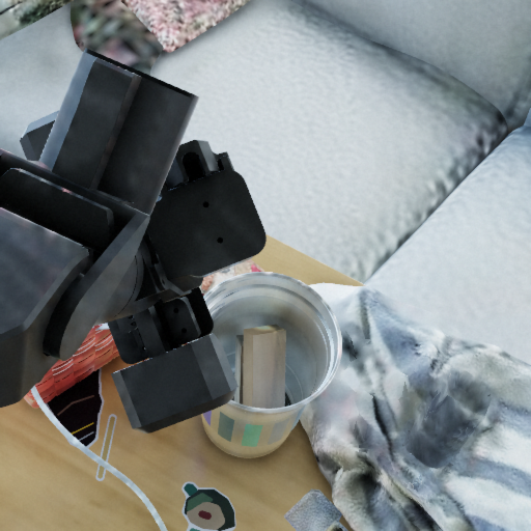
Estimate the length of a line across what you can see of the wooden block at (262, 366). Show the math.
Physical size ~ 2.8 cm
Endpoints: (242, 366), (285, 366)
Apparent size = 285 - 242 = 43 px
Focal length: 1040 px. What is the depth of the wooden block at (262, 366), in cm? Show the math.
Depth = focal length * physical size / apparent size = 1040 * 2.8 / 43 = 67.7 cm
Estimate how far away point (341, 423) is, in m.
0.72
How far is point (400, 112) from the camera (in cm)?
159.4
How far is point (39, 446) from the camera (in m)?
0.72
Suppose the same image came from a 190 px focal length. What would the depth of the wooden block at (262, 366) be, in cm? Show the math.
Depth = focal length * physical size / apparent size = 190 * 2.8 / 43 = 12.4 cm
